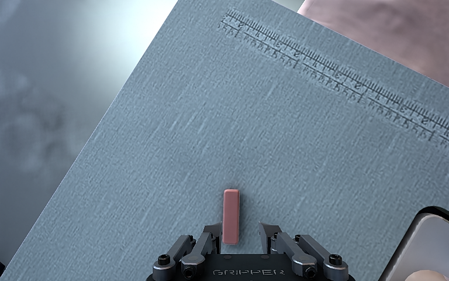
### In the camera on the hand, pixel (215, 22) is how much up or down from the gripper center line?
22.5 cm up

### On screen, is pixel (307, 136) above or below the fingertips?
above

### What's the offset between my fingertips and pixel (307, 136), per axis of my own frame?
7.7 cm to the right / 8.4 cm up / 4.3 cm forward

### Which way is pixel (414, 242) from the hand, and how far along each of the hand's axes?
17.6 cm to the right / 2.5 cm down / 2.4 cm forward

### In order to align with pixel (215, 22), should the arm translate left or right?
left

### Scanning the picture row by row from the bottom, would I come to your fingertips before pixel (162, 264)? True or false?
false

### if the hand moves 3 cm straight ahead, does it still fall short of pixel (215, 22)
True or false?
true

